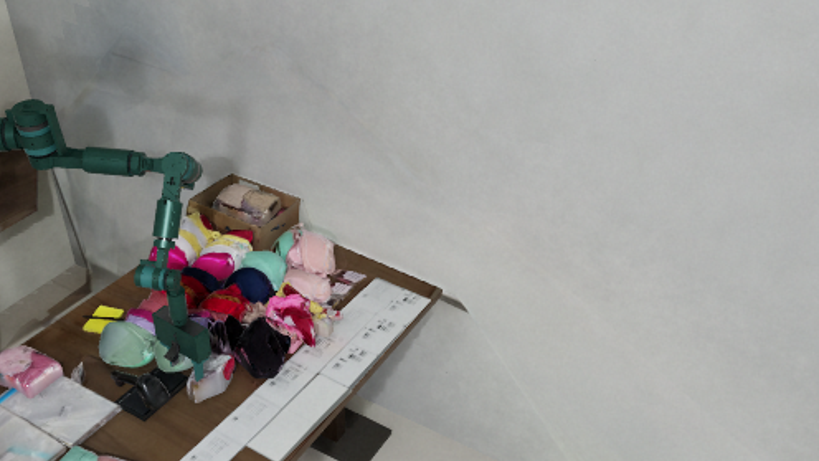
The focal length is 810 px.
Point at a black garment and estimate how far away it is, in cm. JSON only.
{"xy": [261, 351], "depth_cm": 222.5}
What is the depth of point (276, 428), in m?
2.101
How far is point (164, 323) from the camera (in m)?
2.015
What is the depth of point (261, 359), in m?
2.223
